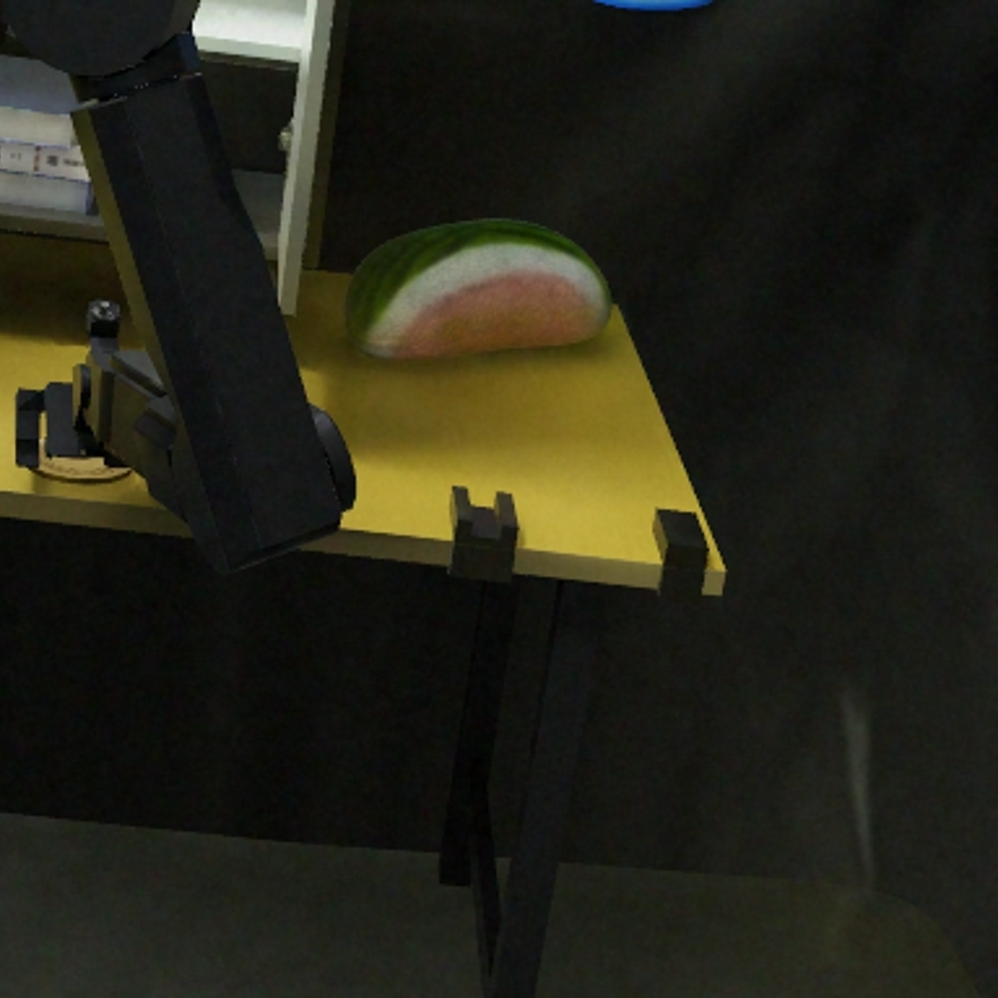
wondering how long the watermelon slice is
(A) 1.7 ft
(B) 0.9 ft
B
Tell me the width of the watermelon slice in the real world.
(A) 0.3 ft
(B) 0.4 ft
B
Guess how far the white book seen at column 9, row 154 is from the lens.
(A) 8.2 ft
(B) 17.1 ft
A
